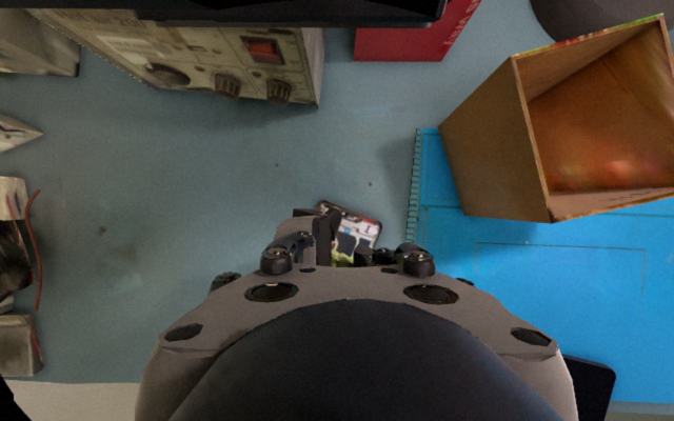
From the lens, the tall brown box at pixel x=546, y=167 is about 0.27 meters away.
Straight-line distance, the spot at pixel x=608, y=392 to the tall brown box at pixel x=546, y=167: 0.26 meters.
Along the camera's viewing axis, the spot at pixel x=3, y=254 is 0.26 meters out.
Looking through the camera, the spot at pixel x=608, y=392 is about 0.28 meters away.
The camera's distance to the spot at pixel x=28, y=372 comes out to 0.29 meters.
